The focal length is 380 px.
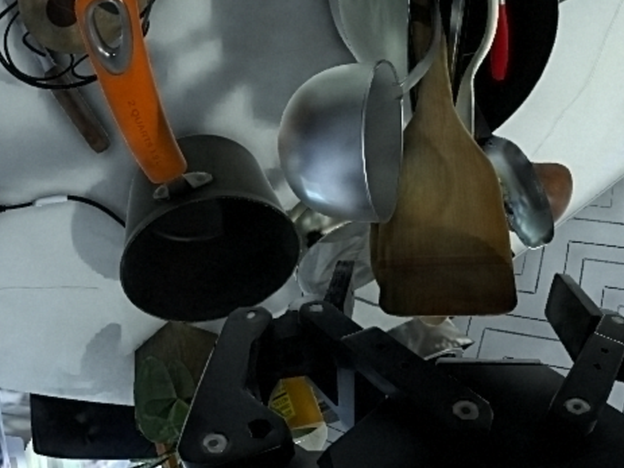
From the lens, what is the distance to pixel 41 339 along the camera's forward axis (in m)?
0.471

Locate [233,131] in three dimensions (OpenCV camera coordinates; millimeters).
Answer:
(-81, -103, 374)

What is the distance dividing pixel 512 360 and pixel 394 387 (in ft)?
0.124

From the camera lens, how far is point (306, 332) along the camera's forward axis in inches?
4.35

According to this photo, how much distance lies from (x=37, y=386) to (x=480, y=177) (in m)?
0.762

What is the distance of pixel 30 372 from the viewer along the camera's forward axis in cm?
51.2

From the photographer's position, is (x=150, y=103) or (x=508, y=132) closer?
(x=150, y=103)

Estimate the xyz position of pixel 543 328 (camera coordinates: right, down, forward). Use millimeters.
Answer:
(537, 217, 756)

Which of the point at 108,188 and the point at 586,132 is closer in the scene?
the point at 108,188

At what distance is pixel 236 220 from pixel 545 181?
33.7 centimetres

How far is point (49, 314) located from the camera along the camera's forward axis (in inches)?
17.60

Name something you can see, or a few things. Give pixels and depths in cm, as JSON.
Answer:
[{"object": "pot", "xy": [209, 219], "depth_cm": 44.3}, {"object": "wooden spatula", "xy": [456, 212], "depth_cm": 16.6}, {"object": "metal ladle", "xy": [351, 135], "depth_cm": 12.2}, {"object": "potted plant", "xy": [162, 383], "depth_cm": 43.3}]

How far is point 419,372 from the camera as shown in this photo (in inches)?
3.03

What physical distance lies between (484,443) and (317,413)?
62.5 cm

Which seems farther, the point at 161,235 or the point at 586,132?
the point at 586,132

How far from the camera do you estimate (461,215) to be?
0.542 ft

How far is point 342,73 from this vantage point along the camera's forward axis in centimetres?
13.1

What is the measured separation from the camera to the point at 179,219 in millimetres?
425
